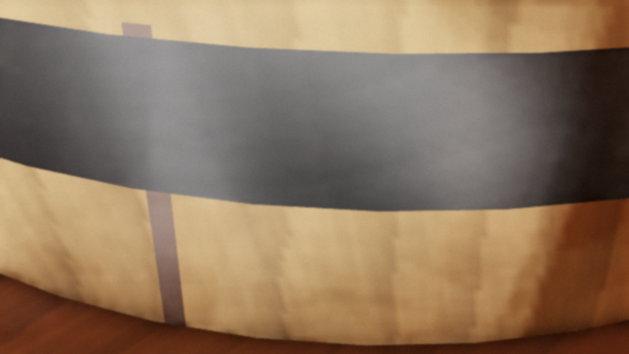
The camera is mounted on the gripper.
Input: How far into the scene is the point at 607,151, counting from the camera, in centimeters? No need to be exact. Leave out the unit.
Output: 2
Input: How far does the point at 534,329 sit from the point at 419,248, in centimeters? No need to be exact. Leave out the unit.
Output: 1
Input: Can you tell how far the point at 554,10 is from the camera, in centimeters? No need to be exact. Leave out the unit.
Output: 2
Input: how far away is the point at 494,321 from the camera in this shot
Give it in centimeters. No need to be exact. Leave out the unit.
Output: 3
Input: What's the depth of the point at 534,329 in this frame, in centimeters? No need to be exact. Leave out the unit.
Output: 3
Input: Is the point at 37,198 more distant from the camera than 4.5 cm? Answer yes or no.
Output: no
